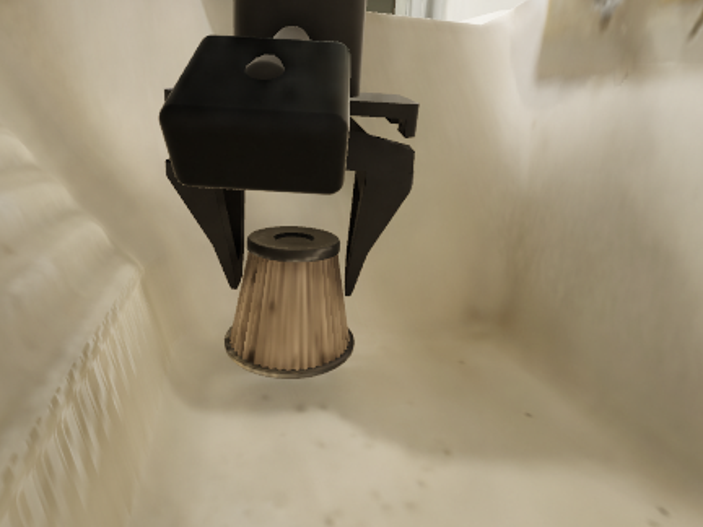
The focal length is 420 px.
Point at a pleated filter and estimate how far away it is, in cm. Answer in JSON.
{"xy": [301, 261], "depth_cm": 19.7}
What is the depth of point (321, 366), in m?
0.204
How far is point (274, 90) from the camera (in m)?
0.095
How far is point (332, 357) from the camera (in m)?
0.209
